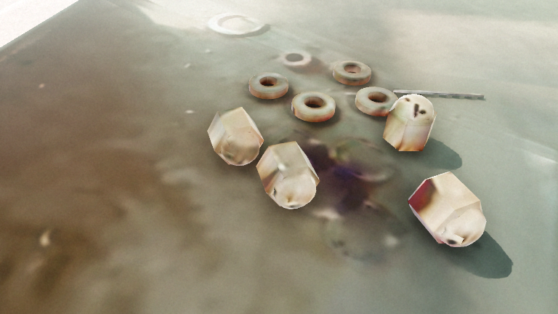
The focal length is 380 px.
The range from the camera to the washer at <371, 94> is 18cm.
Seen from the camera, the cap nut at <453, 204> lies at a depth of 11cm.
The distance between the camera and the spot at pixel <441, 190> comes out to 12cm.
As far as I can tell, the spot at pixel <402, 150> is 16cm from the camera.
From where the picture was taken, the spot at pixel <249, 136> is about 14cm away.
